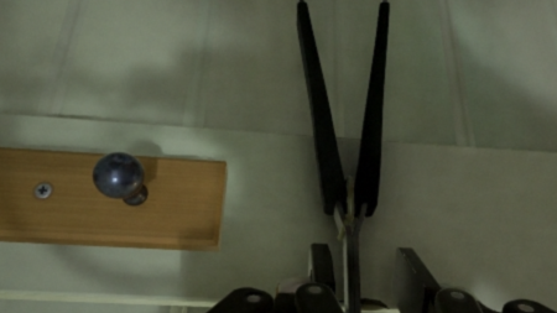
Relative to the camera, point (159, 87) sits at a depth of 24.9 centimetres.
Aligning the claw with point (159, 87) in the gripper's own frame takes 11.0 centimetres left and 7.0 centimetres up.
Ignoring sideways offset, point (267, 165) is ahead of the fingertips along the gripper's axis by 5.3 centimetres.
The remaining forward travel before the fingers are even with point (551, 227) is 4.3 centimetres.
